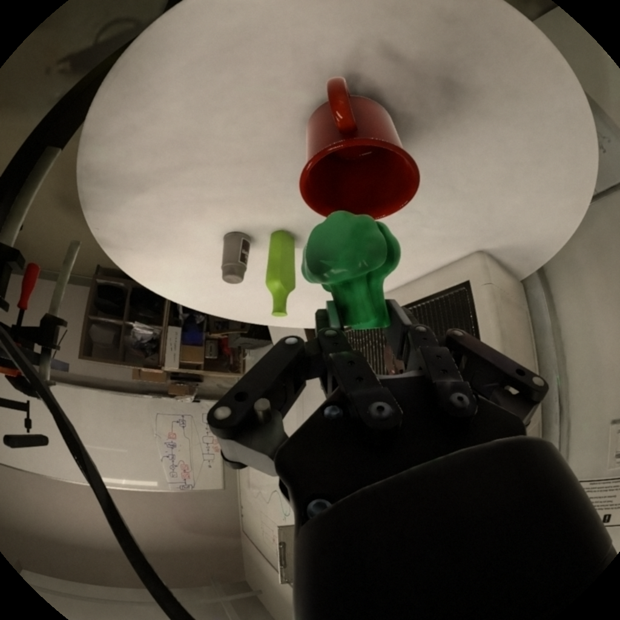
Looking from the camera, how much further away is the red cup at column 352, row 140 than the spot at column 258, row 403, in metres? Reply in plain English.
Compared with the spot at column 258, row 403, the red cup at column 352, row 140 is farther from the lens by 0.062 meters.

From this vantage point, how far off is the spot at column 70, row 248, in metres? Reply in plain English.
The z-distance from the camera to the spot at column 70, row 248 is 0.304 meters.

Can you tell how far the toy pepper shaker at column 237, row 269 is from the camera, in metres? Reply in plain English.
The toy pepper shaker at column 237, row 269 has a depth from the camera of 0.362 meters.

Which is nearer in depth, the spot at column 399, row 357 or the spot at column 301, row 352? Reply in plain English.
Between the spot at column 399, row 357 and the spot at column 301, row 352, the one more in the foreground is the spot at column 301, row 352.

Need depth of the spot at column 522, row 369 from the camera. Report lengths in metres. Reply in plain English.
As far as I can tell, the spot at column 522, row 369 is 0.088 meters from the camera.

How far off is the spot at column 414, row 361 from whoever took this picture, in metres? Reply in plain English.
The distance from the camera to the spot at column 414, row 361 is 0.109 meters.

